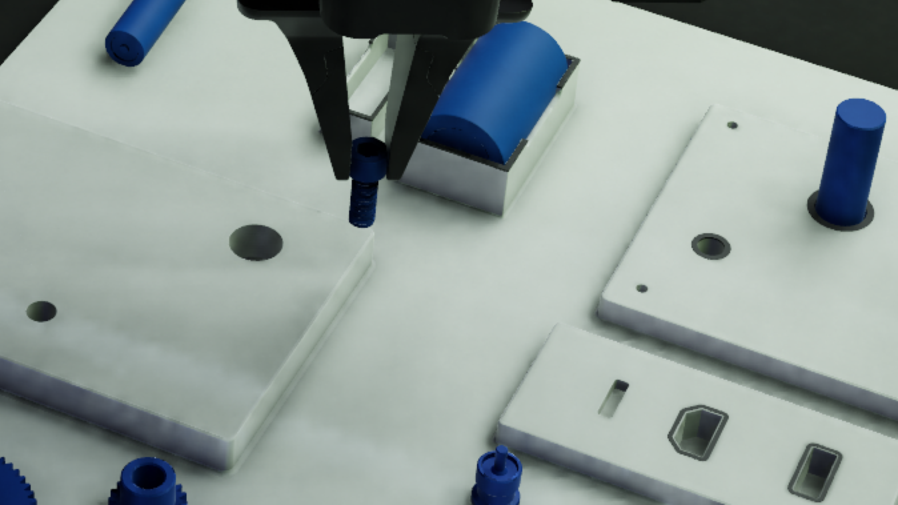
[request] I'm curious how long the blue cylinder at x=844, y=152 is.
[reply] 4 cm.
